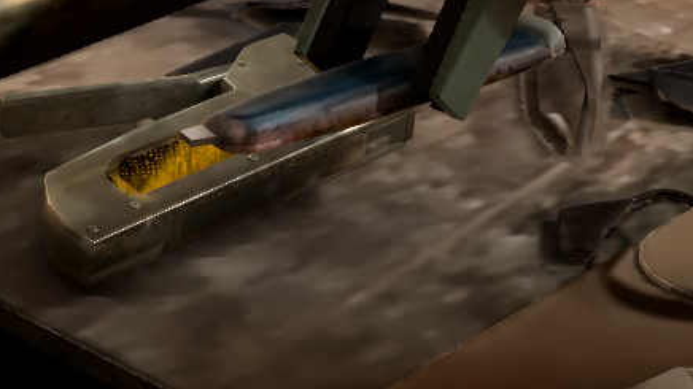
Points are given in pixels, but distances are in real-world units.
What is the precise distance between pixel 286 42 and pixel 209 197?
0.371 ft

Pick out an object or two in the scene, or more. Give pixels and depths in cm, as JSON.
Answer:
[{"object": "dark tapered strip", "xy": [574, 223], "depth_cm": 64.9}, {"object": "black bent strip", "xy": [684, 94], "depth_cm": 74.0}, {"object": "blue utility knife", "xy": [294, 111], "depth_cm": 56.5}]

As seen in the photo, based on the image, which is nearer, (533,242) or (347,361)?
(347,361)

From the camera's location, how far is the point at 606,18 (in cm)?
82.3

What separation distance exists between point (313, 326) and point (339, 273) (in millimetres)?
34

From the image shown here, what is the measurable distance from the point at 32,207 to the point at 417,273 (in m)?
0.140

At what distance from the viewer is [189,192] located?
0.631 meters

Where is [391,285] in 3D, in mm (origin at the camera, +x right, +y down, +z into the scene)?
(15, 30, 621)

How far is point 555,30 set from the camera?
62.9cm

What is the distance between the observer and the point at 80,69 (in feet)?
2.490

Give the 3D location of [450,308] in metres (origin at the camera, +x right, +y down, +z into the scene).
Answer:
(0.034, 0.038, 0.609)

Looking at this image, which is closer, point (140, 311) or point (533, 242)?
point (140, 311)

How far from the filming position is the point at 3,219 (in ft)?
2.137

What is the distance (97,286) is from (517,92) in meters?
0.217

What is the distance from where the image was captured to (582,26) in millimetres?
796

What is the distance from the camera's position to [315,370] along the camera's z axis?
57.6 cm

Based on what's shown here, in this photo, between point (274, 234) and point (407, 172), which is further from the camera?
point (407, 172)

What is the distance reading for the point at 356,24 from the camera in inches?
23.83
